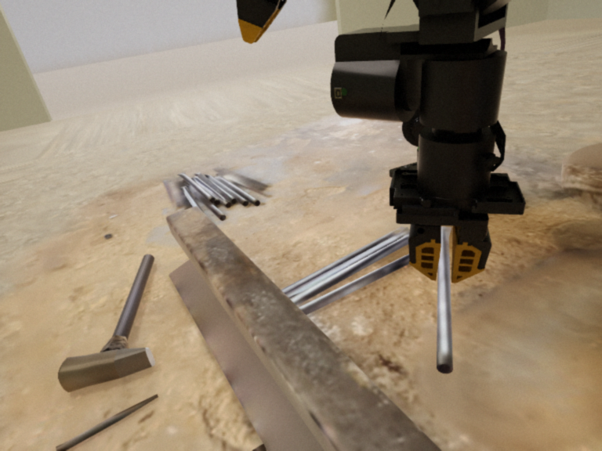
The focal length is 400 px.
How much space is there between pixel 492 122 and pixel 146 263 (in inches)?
18.51

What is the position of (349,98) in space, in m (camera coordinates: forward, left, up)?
(0.326, -0.040, 0.105)

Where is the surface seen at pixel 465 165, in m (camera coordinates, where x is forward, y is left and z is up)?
(0.298, -0.123, 0.045)

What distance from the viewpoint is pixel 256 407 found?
33.7 centimetres

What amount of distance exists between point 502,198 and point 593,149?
1.504 feet

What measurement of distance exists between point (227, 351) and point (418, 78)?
1.007 ft

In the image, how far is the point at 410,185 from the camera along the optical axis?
1.132 feet

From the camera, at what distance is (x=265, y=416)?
32.7 cm

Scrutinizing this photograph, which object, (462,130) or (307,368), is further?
(462,130)

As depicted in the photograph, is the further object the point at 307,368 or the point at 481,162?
the point at 481,162

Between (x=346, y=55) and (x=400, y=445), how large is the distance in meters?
0.278

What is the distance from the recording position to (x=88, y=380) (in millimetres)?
385

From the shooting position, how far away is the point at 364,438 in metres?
0.218

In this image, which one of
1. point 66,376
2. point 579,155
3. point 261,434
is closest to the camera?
point 261,434

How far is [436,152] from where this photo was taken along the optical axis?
0.302 metres

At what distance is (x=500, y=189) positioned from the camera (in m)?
0.325

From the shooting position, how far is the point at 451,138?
0.988 ft

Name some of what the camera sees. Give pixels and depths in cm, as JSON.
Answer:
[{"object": "rusty steel beam", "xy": [249, 311], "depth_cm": 32.6}, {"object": "thin steel punch", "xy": [132, 409], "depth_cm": 35.9}, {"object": "dark handled steel hammer", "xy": [90, 369], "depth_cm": 38.4}]
